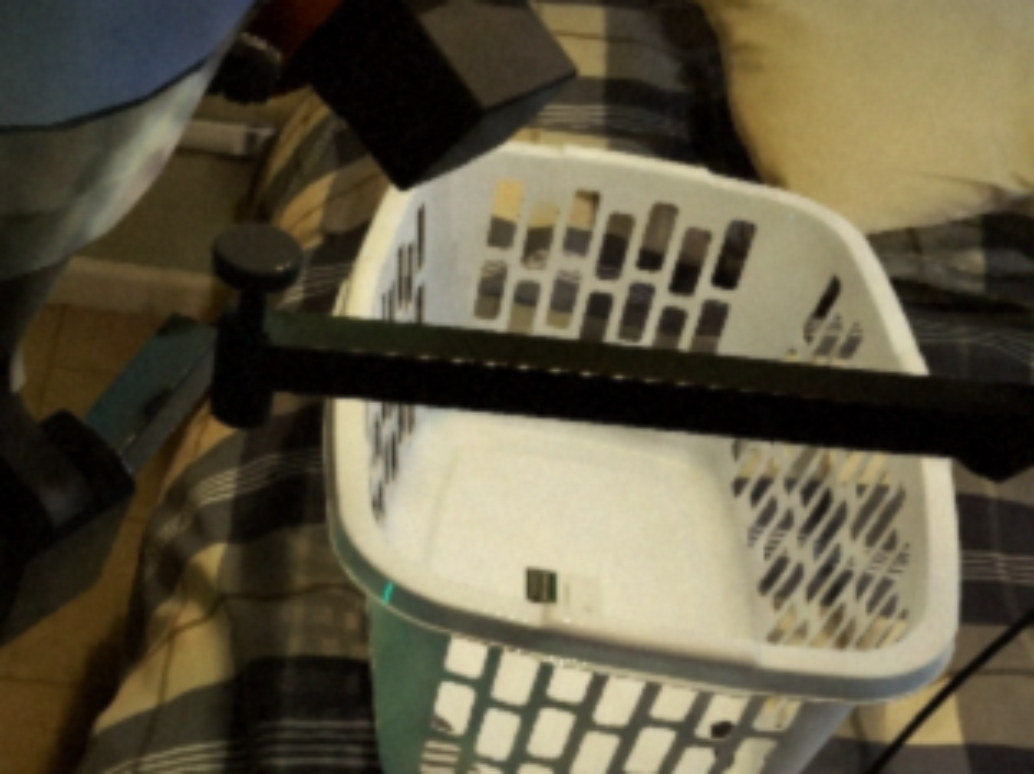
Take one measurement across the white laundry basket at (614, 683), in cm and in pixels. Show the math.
True size ≈ 35.0 cm
Edge pixels: (365, 608), (948, 666)
Apparent size = √((948 − 365)² + (666 − 608)²) = 586 px
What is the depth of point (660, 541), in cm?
143.5
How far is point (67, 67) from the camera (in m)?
0.186
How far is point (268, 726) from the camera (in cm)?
124.2
